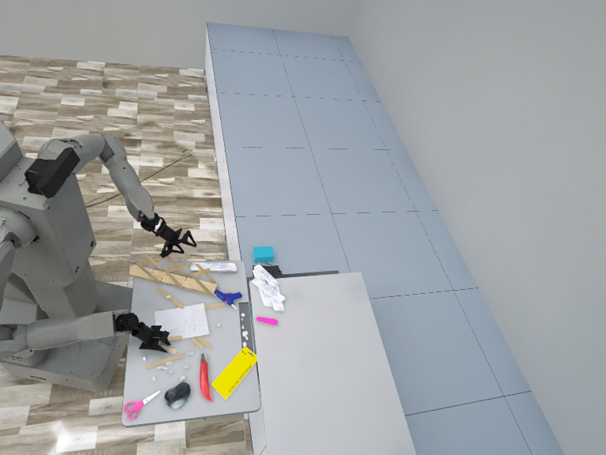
Estimate the distance that separates the black computer mouse at (x=183, y=389) and the point at (x=46, y=212). (Unit: metres) Digits only. -> 0.82
Estimate the distance that separates the point at (x=76, y=169) and the wooden popsicle stick structure at (x=148, y=274). (Unit: metres) Digits only. -> 0.54
Estimate the distance that separates the point at (x=170, y=391) and the yellow blade packet at (x=230, y=374). (Unit: metres) Digits only. -> 0.24
Estimate the distance that separates the teal box at (x=261, y=255) and the red utility knife at (x=203, y=374). (Unit: metres) Digits only. -> 0.72
Estimate the distance that separates the point at (x=62, y=187) and the white paper sheet at (x=196, y=325). (Unit: metres) Digits only. -> 0.79
